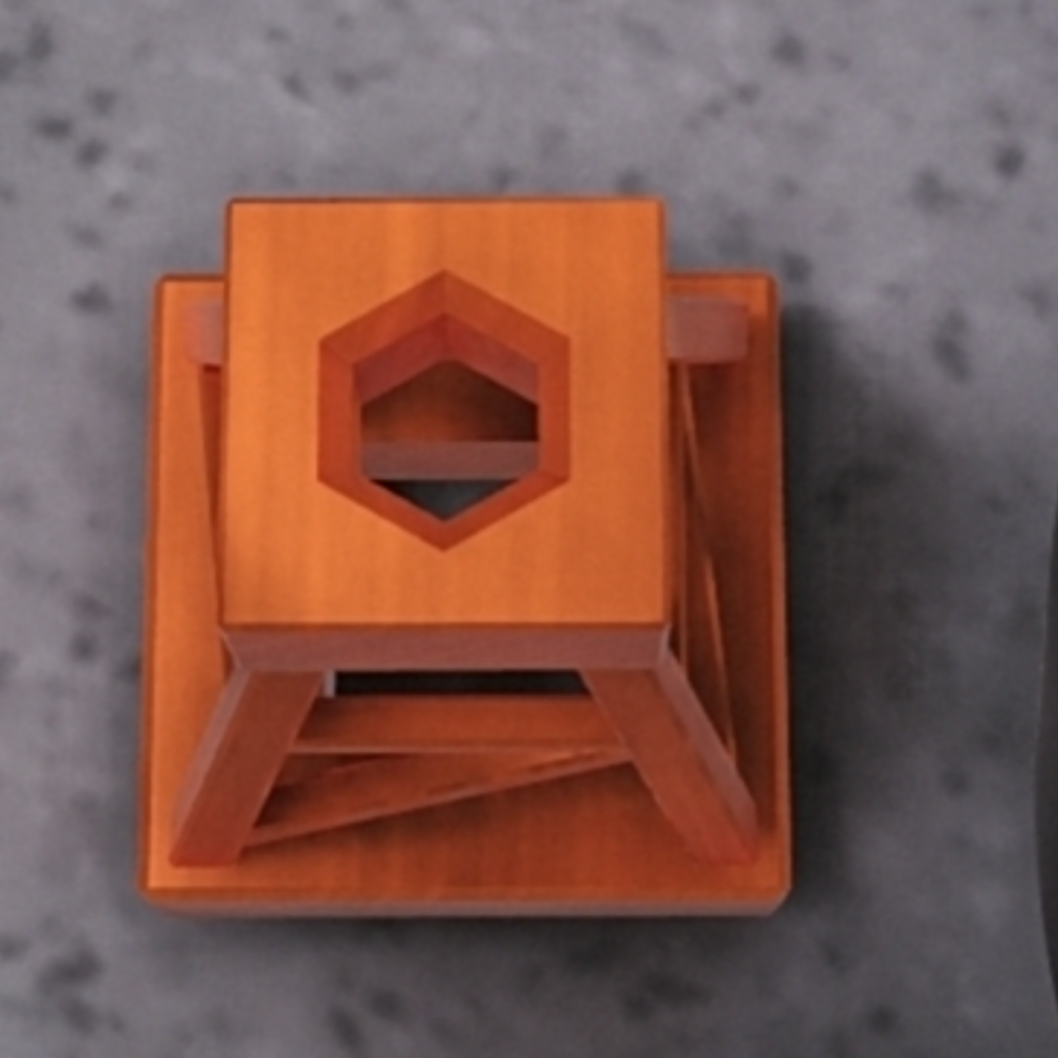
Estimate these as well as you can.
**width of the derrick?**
3.0cm

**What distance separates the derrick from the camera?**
13.6cm

